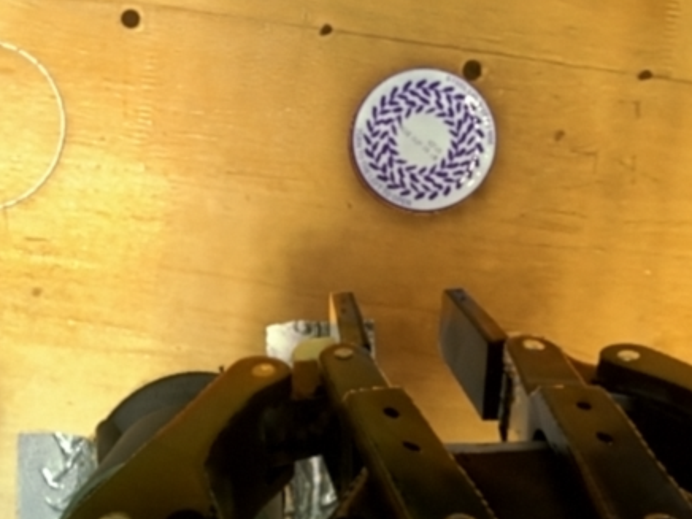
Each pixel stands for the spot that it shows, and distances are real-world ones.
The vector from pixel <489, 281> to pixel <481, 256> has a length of 1.2 centimetres.
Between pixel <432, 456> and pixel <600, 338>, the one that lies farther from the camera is pixel <600, 338>.
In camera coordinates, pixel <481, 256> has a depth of 26.0 centimetres.
